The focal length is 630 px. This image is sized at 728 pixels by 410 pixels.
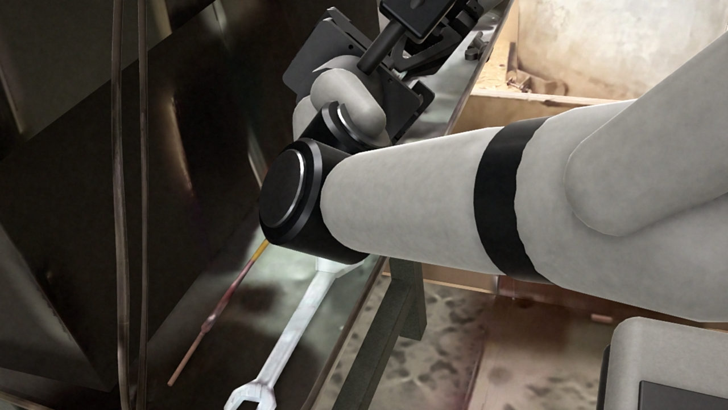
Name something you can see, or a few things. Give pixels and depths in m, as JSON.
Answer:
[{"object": "silver open ended spanner", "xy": [287, 344], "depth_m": 0.457}]

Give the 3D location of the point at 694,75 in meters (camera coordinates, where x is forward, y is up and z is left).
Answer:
(0.149, 0.031, -0.078)

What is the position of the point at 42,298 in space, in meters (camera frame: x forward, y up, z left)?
(0.388, -0.057, 0.198)

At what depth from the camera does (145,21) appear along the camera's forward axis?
0.32 metres

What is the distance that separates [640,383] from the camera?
0.85 metres

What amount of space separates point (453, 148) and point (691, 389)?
29.85 inches

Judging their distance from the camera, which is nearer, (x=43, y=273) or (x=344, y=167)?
(x=344, y=167)

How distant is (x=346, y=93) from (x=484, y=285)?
917 millimetres

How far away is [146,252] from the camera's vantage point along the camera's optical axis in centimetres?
35.0

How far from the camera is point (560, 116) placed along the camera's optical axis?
0.718ft

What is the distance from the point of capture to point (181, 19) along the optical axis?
1.441ft

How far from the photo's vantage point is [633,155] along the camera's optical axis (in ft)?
0.53

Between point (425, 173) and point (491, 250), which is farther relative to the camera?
point (425, 173)

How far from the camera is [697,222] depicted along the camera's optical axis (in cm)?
16.5

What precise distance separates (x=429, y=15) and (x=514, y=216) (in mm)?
275

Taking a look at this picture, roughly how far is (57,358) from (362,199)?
0.914ft

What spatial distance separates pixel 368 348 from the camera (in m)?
1.00

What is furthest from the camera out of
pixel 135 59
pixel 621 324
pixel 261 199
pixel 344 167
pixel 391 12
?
pixel 621 324
